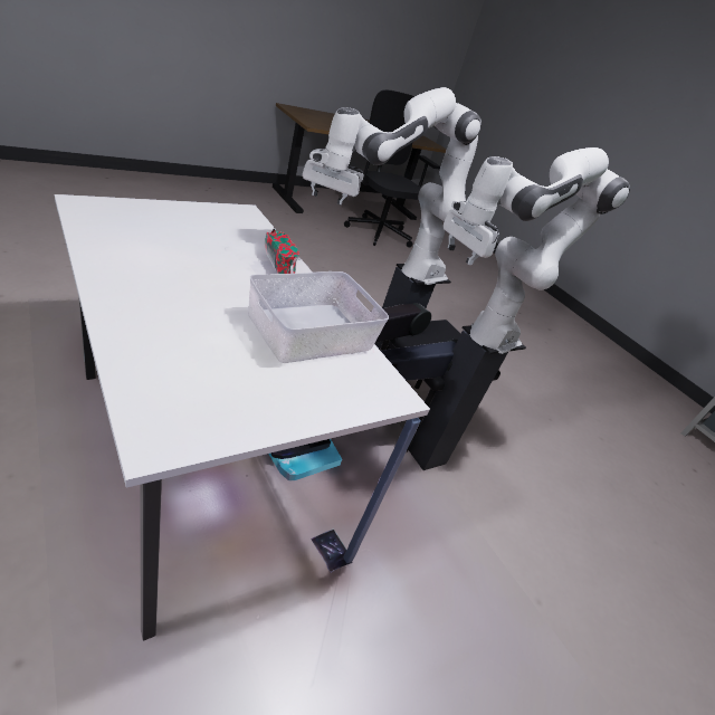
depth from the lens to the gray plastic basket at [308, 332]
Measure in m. 1.28 m.
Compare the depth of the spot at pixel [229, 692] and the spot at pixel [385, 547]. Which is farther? The spot at pixel [385, 547].
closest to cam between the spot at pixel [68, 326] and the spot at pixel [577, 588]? The spot at pixel [577, 588].
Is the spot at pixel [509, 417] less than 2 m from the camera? No.
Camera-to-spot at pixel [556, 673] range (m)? 1.61 m.
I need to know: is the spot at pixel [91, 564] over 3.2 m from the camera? No.
